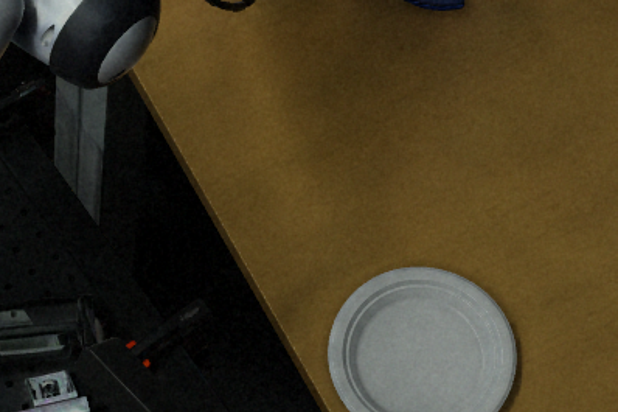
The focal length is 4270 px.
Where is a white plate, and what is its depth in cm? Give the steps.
Location: (460, 349)
Edge pixels: (328, 356), (517, 356)
Size in the image = 517 - 328 = 189 px
Real size ~ 17.5 cm
Distance = focal length * real size / size in the image = 4270 * 17.5 / 189 = 395.4 cm
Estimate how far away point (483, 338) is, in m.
3.973
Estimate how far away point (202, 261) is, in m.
4.801
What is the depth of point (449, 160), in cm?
403.5
